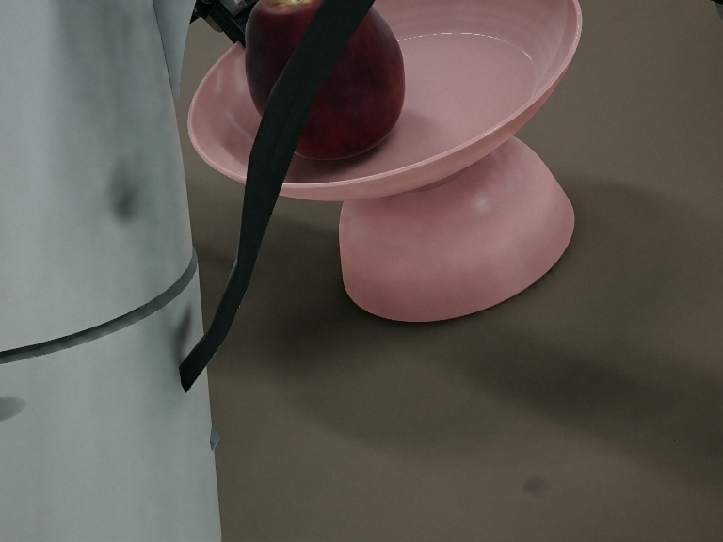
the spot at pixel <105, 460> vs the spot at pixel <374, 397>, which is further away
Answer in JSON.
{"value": "spot at pixel <374, 397>"}
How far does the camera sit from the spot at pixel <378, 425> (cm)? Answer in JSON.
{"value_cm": 113.4}
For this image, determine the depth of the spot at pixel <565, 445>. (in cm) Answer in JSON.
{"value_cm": 108.1}
